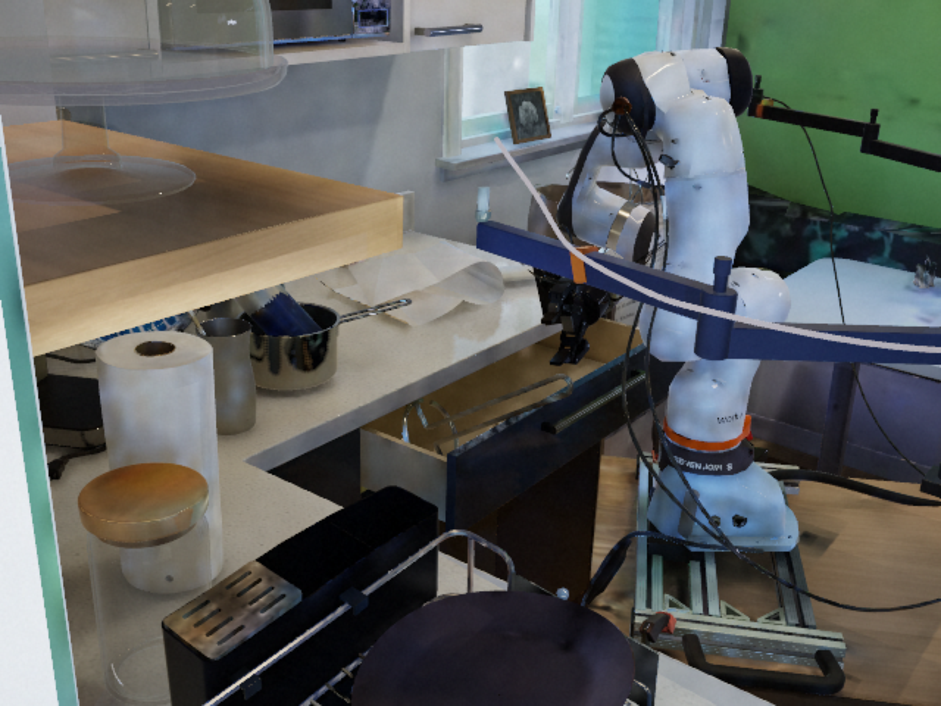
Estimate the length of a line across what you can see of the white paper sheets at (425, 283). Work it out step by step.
True size: about 29.8 cm
Opposite edges: (358, 302), (495, 265)
Size in pixels = sqrt((495 - 358)^2 + (302 - 265)^2) = 142 px
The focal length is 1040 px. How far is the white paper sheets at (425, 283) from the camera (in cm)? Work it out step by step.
Depth = focal length * true size / size in pixels = 1040 * 29.8 / 142 = 218.3 cm
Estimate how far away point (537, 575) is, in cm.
235.6
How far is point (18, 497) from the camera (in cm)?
49.3
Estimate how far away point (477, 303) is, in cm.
213.2
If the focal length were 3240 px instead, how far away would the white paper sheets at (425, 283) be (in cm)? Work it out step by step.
Depth = focal length * true size / size in pixels = 3240 * 29.8 / 142 = 679.9 cm
